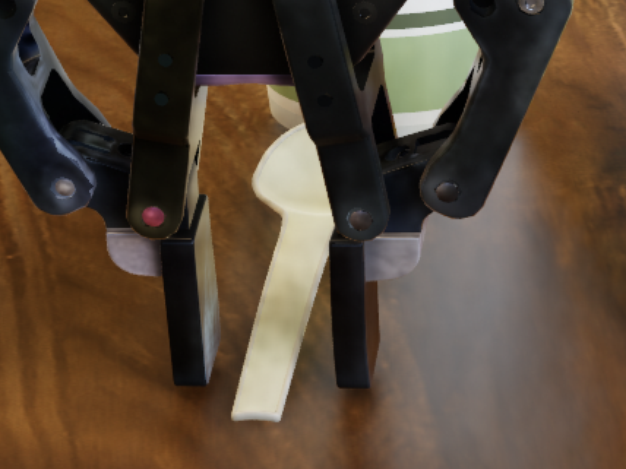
Query: If you stretched a string from the surface at <378, 101> straight to the spoon at <307, 208>, how long would it be?
Result: 11.3 cm
Query: Please verify whether the lens is less than 70 cm from the spoon at <307, 208>. Write 1 for yes and 0 for no.
Result: 0
Query: Could you check if the surface at <62, 368> is closer to the camera than 200 cm? Write 1 for yes and 0 for no.
Result: 1
Query: If I drew a straight line from the surface at <247, 165> to the surface at <196, 40>, how long would it be?
Result: 17.8 cm
Query: Need depth of the surface at <196, 40> from the camera.
Result: 97.5 cm
Query: How far away does the surface at <294, 170> sit from the point where this was shot?
Result: 112.9 cm
